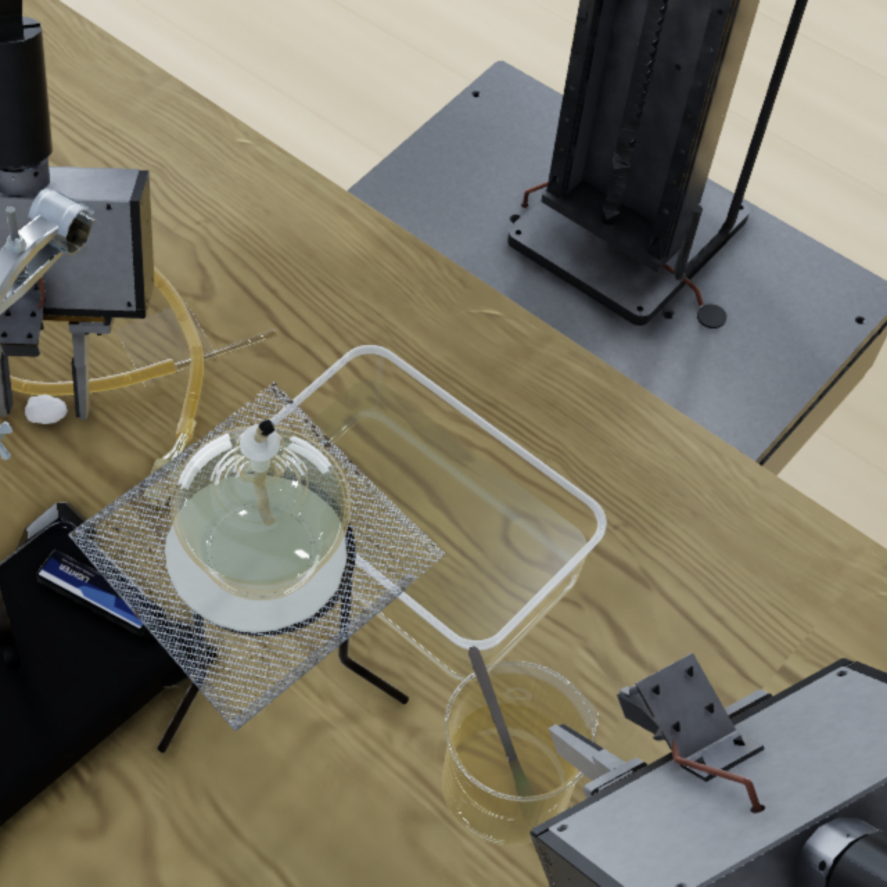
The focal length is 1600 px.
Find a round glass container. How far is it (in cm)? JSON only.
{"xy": [246, 512], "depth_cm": 79.7}
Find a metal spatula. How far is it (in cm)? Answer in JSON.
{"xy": [484, 682], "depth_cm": 88.0}
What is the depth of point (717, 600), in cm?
99.2
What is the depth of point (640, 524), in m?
1.025
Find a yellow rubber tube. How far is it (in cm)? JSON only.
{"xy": [194, 354], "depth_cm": 109.5}
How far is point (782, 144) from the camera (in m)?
2.188
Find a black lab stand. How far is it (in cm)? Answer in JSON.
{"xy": [9, 664], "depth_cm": 96.0}
